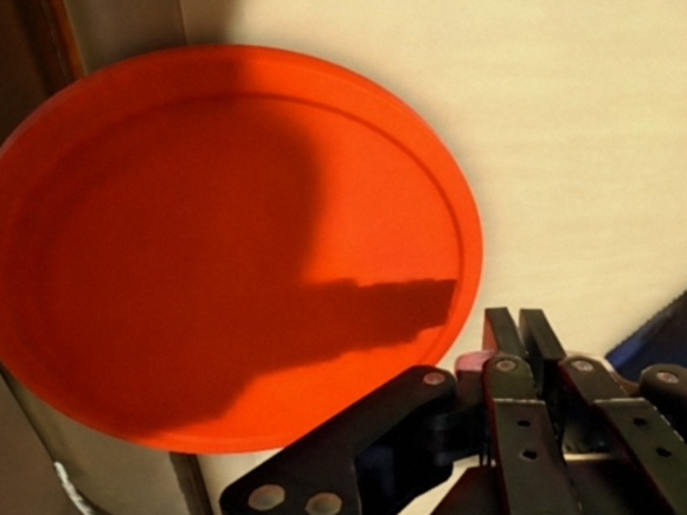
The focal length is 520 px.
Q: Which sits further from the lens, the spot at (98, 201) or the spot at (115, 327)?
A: the spot at (115, 327)
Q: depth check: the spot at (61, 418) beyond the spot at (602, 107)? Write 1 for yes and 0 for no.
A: 1
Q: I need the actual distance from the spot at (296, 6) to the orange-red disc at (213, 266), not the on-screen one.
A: approximately 76mm
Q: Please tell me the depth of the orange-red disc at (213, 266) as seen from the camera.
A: approximately 170mm
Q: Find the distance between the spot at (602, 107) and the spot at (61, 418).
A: approximately 315mm
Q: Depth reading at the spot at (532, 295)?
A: approximately 220mm
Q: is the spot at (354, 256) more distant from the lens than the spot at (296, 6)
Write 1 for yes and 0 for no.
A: 1
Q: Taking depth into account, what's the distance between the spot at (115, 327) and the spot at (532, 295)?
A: approximately 159mm
